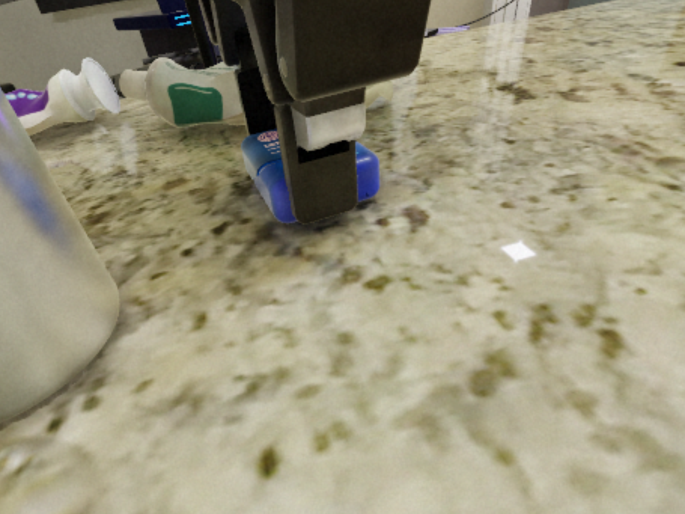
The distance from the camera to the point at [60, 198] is 0.080 m.
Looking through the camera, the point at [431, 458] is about 0.068 m away.
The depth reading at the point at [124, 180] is 0.170 m.
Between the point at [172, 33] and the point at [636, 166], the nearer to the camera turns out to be the point at [636, 166].
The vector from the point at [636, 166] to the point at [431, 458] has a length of 0.130 m.
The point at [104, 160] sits 0.193 m from the camera.
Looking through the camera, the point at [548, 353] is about 0.084 m away.
